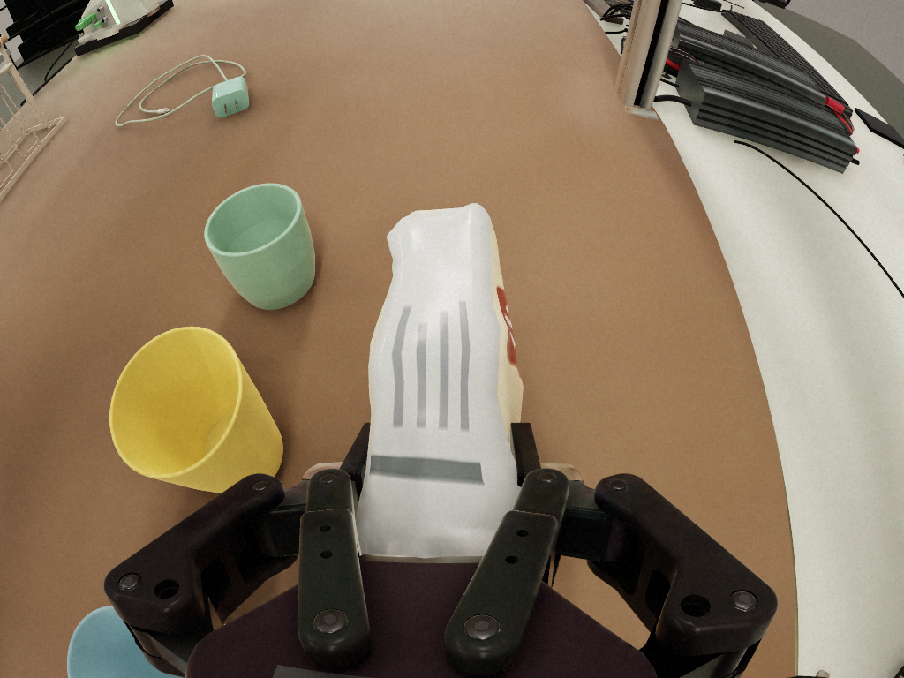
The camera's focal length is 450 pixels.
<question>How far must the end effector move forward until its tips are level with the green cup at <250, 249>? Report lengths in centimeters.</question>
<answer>15.0</answer>
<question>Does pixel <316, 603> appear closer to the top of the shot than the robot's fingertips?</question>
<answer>no</answer>
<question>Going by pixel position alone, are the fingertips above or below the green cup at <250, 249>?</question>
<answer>below</answer>
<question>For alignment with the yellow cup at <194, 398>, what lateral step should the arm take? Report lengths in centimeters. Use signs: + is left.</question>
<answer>+14.6</answer>
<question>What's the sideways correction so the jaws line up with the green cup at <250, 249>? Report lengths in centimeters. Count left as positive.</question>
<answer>+15.1</answer>
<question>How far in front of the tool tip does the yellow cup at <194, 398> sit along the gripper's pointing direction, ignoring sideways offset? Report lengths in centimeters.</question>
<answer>5.3</answer>
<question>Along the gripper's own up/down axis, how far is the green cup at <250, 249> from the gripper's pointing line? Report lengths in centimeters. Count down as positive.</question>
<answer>-6.6</answer>
